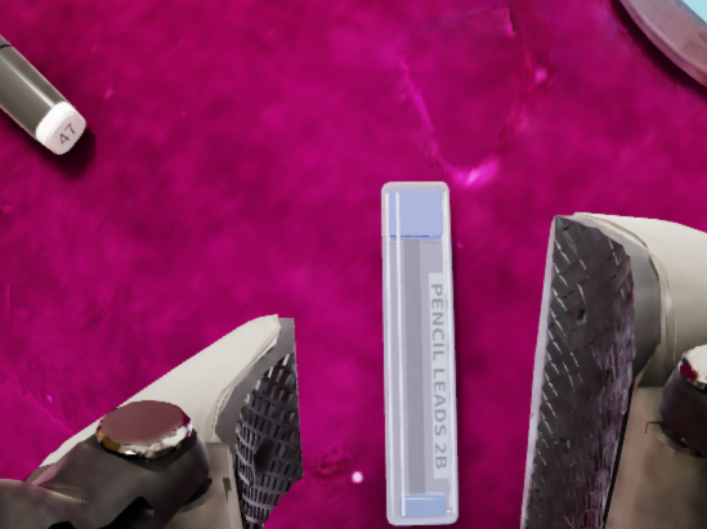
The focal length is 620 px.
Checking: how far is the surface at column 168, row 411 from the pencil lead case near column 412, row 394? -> roughly 0.085 m
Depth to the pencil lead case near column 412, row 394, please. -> roughly 0.128 m
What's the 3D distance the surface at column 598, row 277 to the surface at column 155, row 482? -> roughly 0.049 m
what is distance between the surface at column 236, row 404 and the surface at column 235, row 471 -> roughly 0.010 m
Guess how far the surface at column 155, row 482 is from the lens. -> roughly 0.043 m
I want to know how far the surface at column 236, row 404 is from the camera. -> roughly 0.068 m
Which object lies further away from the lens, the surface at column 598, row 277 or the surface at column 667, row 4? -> the surface at column 667, row 4
